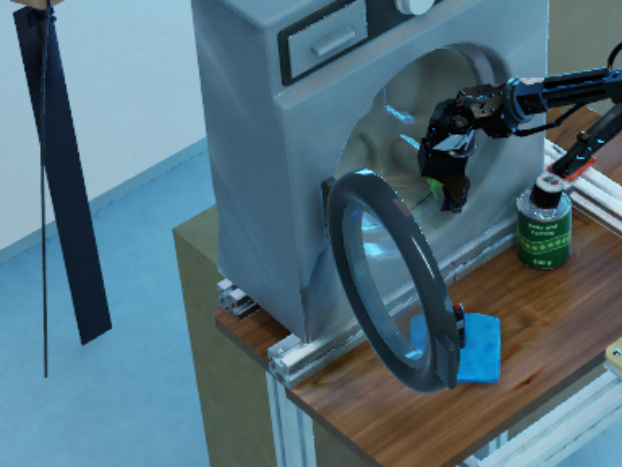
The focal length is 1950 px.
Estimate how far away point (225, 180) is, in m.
2.172
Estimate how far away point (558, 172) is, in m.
2.417
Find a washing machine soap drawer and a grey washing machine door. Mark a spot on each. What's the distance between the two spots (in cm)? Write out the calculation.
Washing machine soap drawer: pixel (303, 52), depth ~ 197.8 cm
Grey washing machine door: pixel (358, 208), depth ~ 201.4 cm
Offset across the image ~ 16.7 cm
Depth offset = 201.4 - 197.8 = 3.6 cm
Total distance = sqrt(offset across the image**2 + depth offset**2) = sqrt(16.7**2 + 3.6**2) = 17.1 cm
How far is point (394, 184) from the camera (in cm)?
232.3
